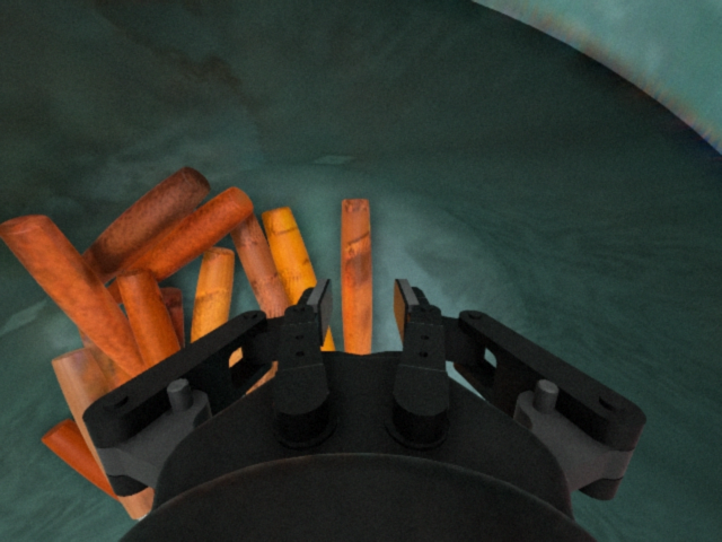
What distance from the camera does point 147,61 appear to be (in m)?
0.112

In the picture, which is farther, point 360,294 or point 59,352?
point 59,352

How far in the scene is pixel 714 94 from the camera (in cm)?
7.6

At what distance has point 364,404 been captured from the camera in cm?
6.8

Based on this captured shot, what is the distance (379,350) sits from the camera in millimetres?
274

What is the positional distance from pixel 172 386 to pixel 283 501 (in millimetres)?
66

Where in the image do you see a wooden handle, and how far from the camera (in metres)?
[354,331], 0.240 metres

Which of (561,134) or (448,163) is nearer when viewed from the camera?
(561,134)

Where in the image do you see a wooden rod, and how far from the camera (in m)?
[45, 259], 0.168 m

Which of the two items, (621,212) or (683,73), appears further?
(621,212)

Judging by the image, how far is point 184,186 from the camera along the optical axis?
0.175 m

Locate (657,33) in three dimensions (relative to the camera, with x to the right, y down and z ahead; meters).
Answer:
(0.079, -0.063, 0.073)

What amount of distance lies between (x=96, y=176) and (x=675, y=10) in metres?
0.276

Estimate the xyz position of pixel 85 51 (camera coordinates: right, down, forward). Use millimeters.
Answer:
(-105, -83, 103)

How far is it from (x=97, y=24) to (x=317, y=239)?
17.4 cm

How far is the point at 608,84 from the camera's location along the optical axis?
7.9 centimetres

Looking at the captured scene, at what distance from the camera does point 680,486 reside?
0.578ft

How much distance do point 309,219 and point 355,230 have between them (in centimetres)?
5.1

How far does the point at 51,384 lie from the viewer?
260mm
